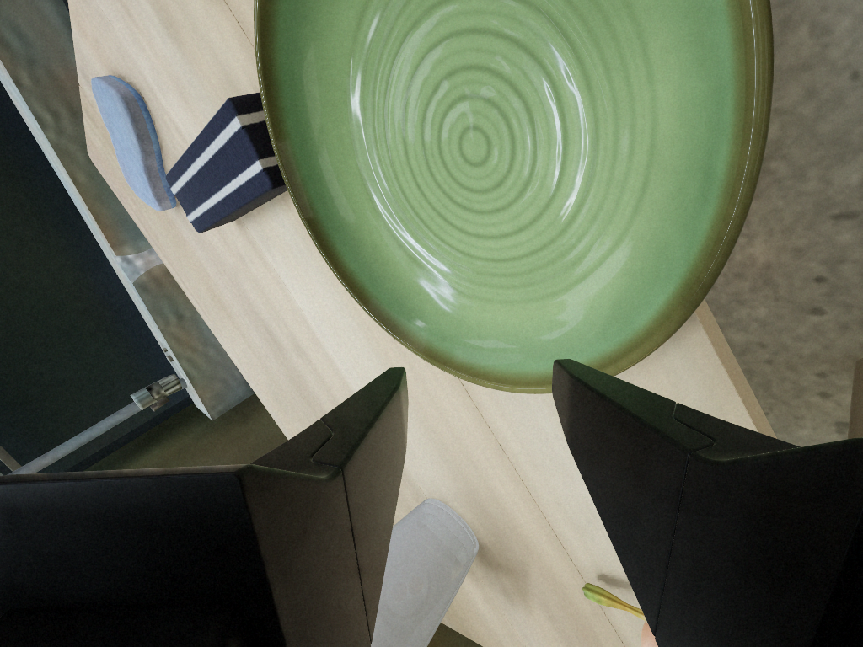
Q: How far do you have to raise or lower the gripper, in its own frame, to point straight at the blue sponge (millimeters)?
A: 86 millimeters up
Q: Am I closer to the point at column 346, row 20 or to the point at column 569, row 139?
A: the point at column 569, row 139
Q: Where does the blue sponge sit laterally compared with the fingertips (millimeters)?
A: 276 millimeters to the left
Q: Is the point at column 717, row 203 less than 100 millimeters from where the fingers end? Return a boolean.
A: true
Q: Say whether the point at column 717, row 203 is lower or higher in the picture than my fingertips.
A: higher
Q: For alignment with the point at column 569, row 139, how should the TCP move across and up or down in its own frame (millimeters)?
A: 35 millimeters to the right and 62 millimeters up
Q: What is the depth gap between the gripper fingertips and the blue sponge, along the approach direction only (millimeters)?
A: ~311 millimeters
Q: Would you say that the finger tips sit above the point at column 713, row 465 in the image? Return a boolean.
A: true
